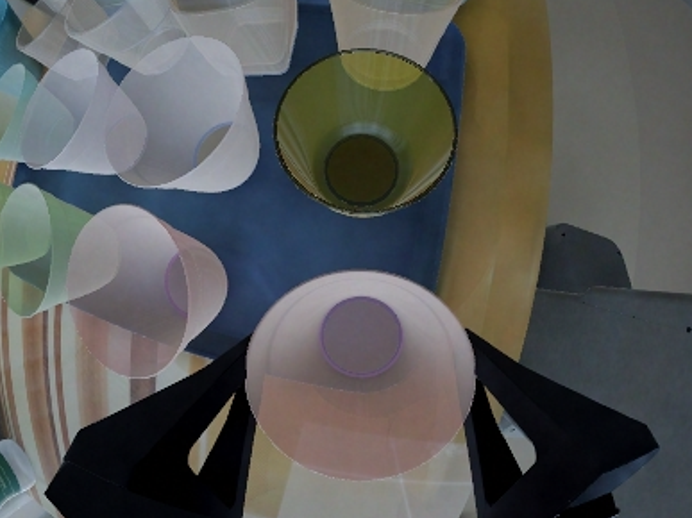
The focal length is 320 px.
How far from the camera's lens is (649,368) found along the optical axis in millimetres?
144

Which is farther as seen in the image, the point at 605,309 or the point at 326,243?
the point at 605,309

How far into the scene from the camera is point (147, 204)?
18.9 centimetres

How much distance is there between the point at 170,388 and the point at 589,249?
0.722 meters

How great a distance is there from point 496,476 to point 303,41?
0.842 feet

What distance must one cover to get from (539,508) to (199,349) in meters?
0.182

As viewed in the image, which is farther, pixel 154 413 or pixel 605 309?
pixel 605 309

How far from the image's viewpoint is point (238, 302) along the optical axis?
18.7cm

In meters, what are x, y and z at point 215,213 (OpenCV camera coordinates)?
(-0.081, -0.027, 0.188)

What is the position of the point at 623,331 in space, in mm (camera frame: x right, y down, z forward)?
(214, 60, 182)

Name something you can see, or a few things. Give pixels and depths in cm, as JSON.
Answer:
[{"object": "clear square-based glass", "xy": [226, 2], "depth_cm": 16.1}, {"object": "olive yellow cup", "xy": [365, 156], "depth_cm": 18.2}, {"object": "pink plastic cup", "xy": [310, 354], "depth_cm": 15.6}, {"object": "frosted white cup", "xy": [170, 115], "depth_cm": 15.3}]

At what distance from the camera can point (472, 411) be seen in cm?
9.2

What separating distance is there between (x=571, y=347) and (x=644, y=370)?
9.6 cm

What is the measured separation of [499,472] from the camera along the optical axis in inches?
3.05

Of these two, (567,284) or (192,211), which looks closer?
(192,211)

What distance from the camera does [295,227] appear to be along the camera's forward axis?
0.187m

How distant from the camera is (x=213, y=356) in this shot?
17.5 cm

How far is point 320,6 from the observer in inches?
7.20
